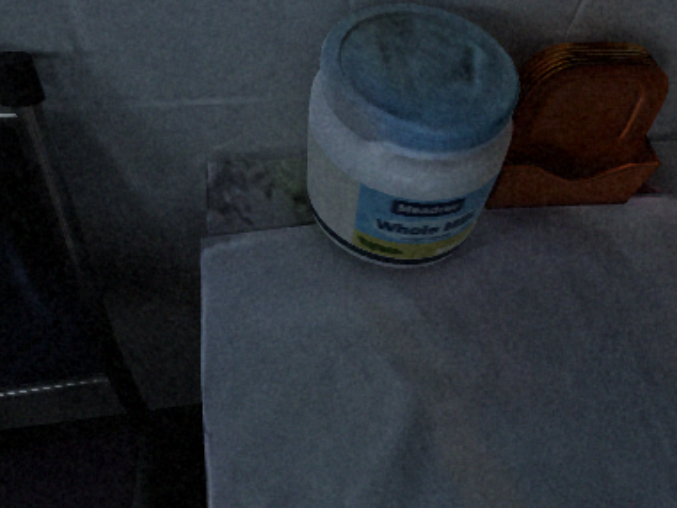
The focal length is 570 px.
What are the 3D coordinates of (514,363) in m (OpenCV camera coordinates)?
(0.152, 0.093, 0.482)

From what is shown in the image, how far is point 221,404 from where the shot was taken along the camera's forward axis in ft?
1.480

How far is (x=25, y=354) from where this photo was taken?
1.982ft

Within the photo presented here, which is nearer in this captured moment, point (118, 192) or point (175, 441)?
point (118, 192)

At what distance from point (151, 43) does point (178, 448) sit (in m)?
0.713

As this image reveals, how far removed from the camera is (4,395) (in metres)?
0.650

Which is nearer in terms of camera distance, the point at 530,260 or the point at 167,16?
the point at 167,16

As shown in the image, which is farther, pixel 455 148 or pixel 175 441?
pixel 175 441

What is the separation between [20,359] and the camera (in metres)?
0.608

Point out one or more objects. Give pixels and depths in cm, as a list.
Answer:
- white jar (382, 217): 45.0 cm
- orange plate holder (605, 187): 55.0 cm

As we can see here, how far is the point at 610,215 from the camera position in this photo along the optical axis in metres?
0.573

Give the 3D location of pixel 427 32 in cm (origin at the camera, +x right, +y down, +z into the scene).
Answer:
(6.9, -17.0, 43.1)

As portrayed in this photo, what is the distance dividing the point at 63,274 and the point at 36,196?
0.084 metres

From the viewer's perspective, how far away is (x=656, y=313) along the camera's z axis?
51.5 cm

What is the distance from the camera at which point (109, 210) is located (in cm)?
63.7

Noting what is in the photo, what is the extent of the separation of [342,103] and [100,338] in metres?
0.371

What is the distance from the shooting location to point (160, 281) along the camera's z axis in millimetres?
778

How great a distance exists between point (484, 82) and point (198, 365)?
2.590 feet
